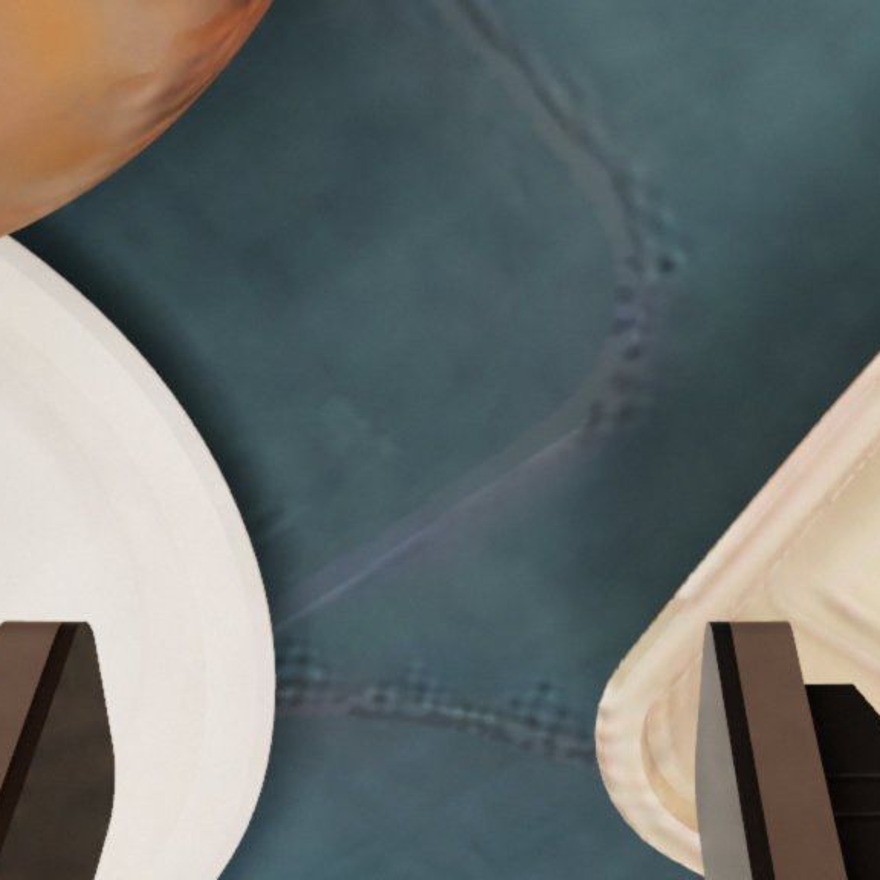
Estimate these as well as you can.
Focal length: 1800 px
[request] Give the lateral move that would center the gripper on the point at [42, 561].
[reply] 8.2 cm to the left
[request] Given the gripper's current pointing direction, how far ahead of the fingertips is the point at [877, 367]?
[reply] 10.6 cm
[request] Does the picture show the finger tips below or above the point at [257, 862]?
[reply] above
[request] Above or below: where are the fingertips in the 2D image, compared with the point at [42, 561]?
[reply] below
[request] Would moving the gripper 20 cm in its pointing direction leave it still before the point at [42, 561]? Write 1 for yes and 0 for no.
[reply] 0
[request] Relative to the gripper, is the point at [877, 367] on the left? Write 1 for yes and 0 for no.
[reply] 0
